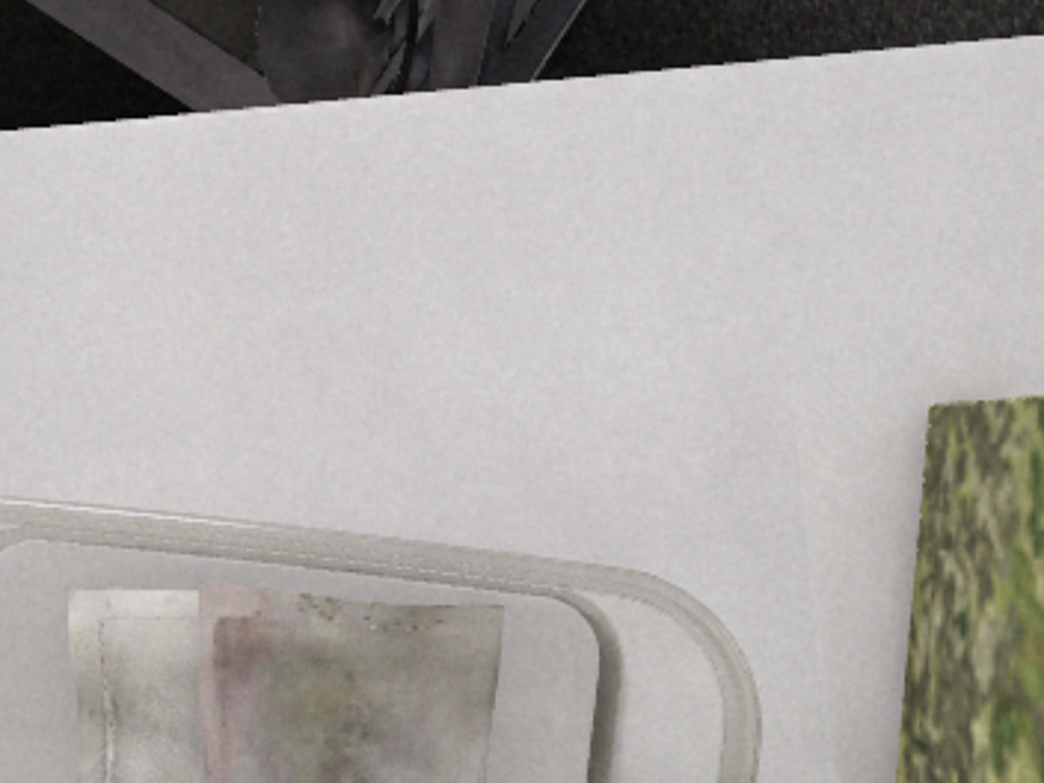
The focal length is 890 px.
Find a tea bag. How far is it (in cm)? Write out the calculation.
Location: (404, 725)
Opposite edges: (204, 747), (486, 772)
Span in pixels = sqrt((486 - 204)^2 + (772 - 747)^2) = 283 px
True span: about 6.0 cm
Distance = focal length * true span / span in pixels = 890 * 6.0 / 283 = 18.9 cm
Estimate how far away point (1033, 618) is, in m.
0.17
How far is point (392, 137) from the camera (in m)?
0.21
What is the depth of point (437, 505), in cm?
21.1
